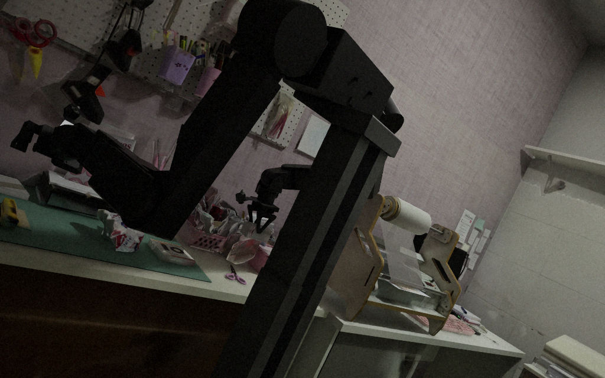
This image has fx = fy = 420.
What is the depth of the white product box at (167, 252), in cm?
116.5
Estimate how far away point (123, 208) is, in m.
0.668
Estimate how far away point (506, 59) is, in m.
2.346
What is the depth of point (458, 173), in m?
2.421
